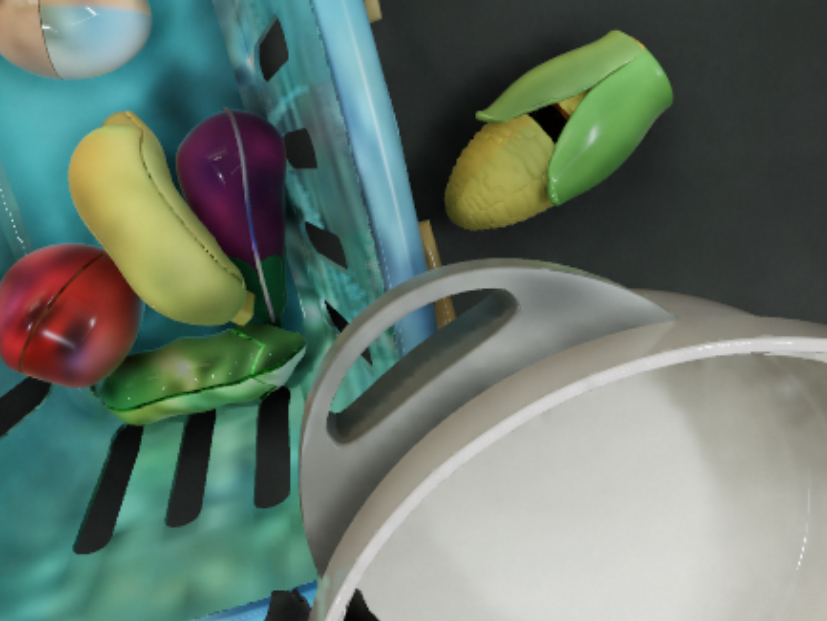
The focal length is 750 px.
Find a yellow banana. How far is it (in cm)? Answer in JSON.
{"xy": [132, 224], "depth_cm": 25.3}
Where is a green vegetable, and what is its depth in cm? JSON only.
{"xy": [174, 407], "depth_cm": 29.8}
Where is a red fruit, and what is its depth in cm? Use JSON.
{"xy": [62, 352], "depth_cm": 26.1}
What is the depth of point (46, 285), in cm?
25.7
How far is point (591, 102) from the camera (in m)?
0.247
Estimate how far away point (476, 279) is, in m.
0.096
